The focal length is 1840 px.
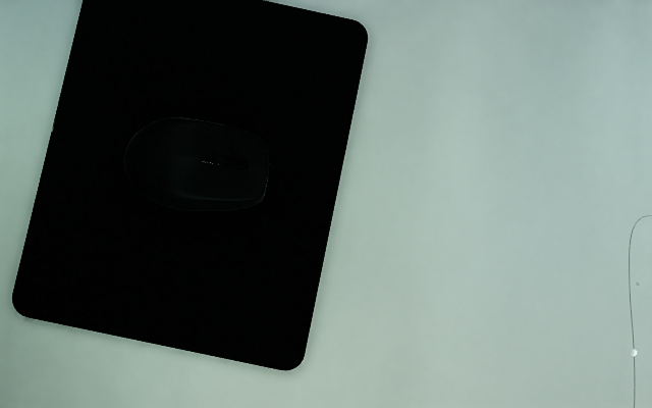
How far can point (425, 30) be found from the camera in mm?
1333

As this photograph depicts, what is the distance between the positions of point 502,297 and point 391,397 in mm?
106

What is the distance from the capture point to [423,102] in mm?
1321

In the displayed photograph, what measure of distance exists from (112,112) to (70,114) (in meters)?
0.03

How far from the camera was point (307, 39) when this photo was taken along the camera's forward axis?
1.32m

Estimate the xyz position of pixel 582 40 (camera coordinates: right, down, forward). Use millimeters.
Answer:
(186, -119, 1341)

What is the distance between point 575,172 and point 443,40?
0.441ft

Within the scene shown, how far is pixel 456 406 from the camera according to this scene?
1276 mm

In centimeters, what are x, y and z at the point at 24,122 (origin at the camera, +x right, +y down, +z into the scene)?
(-21.1, -5.7, 129.3)

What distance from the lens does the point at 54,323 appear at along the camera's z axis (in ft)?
4.15

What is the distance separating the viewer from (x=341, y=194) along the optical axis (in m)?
1.30

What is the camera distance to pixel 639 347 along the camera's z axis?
1296mm

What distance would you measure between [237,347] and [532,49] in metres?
0.30

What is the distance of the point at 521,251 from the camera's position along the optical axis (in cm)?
130.4
